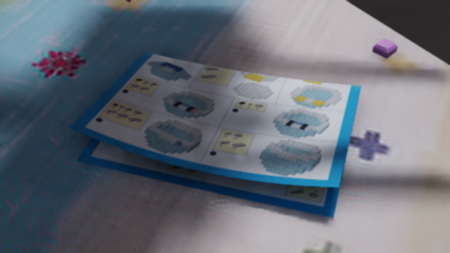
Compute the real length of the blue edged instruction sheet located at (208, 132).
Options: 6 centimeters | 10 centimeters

10 centimeters

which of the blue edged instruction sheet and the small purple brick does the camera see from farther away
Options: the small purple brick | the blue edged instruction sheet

the small purple brick

